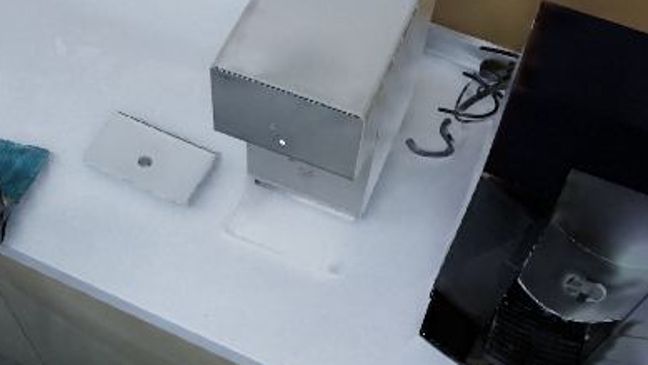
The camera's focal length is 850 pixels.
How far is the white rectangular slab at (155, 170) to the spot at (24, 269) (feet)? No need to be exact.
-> 1 foot.
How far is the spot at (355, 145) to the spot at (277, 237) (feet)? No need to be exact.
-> 1 foot.
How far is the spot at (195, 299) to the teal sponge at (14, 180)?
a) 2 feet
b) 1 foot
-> b
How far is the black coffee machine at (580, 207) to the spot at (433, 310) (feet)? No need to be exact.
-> 1 foot.
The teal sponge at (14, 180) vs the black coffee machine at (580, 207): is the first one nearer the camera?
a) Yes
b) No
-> b
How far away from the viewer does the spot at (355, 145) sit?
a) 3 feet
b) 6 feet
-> a
